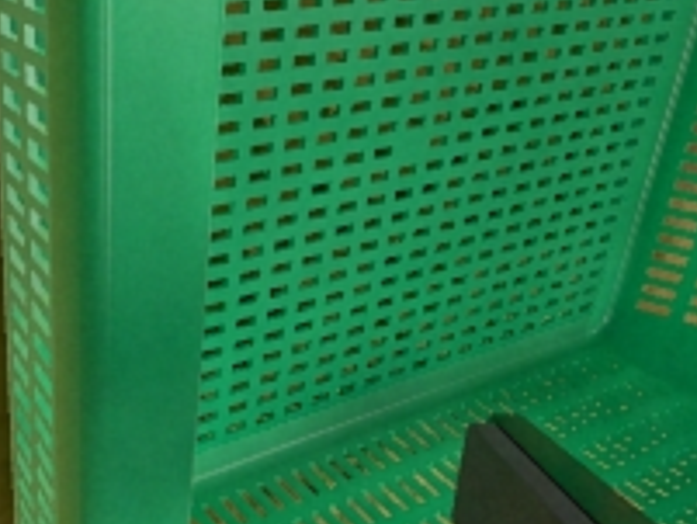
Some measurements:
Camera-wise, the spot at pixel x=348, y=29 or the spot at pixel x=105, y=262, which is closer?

the spot at pixel x=105, y=262

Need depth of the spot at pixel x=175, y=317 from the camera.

approx. 4.6 inches

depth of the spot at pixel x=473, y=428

approx. 4.8 inches

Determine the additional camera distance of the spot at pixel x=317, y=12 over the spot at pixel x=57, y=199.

approx. 5.8 inches

